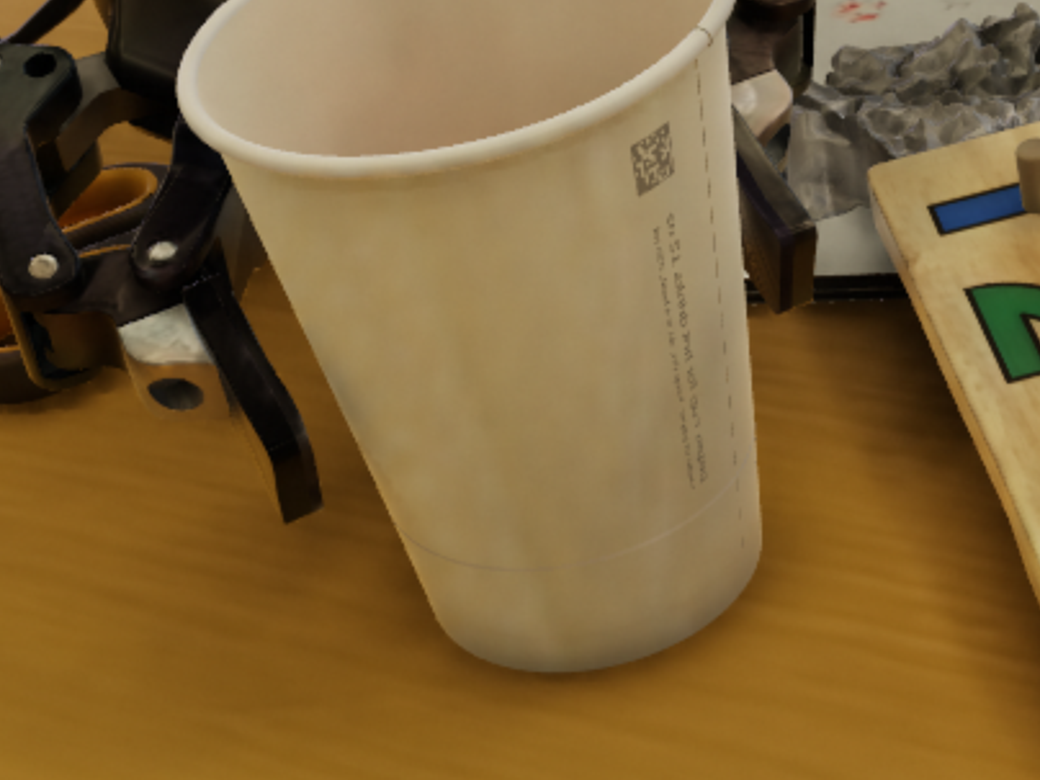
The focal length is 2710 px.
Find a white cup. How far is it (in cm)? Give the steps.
Location: (492, 189)
Edges: (283, 289), (743, 270)
Size in pixels = √((743 − 283)² + (289 − 270)²) = 460 px
Real size ≈ 7.2 cm
Distance = focal length × real size ÷ size in pixels = 2710 × 7.2 ÷ 460 = 42.4 cm
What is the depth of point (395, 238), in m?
0.39
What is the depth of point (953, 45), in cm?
55.3
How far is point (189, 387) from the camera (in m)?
0.45
